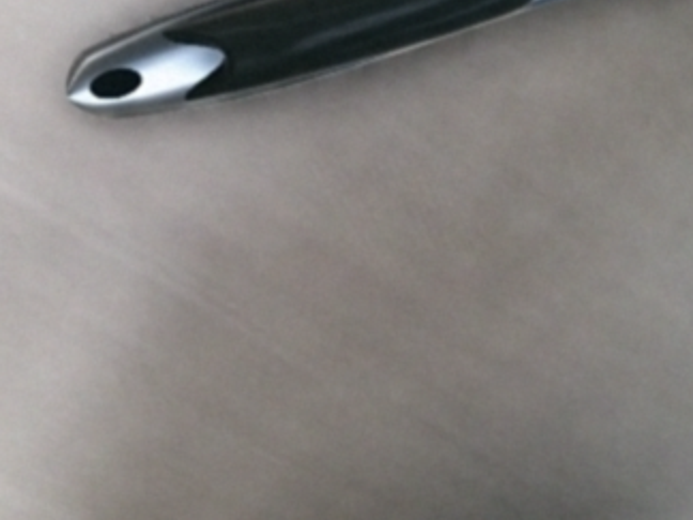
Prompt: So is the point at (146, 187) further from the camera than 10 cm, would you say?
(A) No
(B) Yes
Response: (B) Yes

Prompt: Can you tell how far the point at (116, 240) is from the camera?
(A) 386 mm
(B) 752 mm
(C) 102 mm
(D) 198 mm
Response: (D) 198 mm

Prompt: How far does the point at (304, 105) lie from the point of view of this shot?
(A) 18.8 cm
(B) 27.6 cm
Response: (A) 18.8 cm

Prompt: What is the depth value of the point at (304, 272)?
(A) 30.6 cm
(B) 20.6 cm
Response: (B) 20.6 cm

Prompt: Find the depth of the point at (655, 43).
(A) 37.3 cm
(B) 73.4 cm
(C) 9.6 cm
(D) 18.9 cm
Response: (D) 18.9 cm

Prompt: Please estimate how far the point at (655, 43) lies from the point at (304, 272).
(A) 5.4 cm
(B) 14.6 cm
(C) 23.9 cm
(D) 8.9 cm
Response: (D) 8.9 cm

